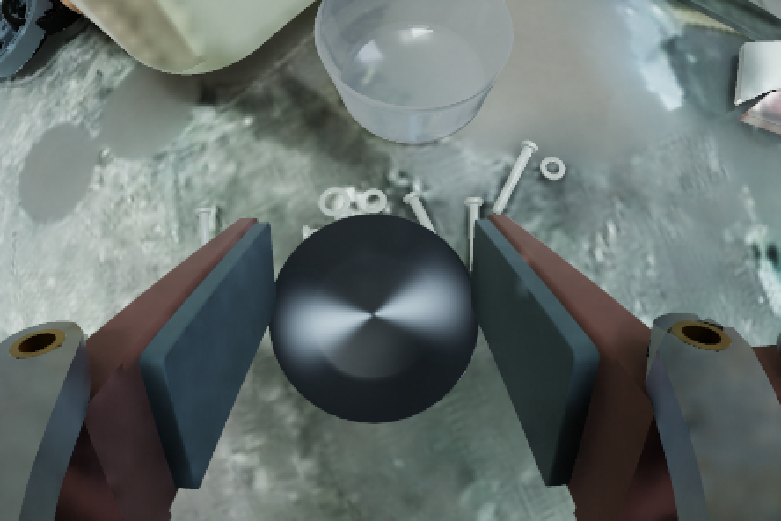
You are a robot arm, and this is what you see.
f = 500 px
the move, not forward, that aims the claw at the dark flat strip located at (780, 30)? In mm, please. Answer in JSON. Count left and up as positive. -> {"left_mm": -219, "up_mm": 97}
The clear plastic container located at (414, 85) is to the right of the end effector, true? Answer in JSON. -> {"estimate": true}
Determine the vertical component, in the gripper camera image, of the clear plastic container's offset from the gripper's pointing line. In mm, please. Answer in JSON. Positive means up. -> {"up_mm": 41}
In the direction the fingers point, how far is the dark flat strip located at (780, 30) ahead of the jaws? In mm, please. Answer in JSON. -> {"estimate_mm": 119}
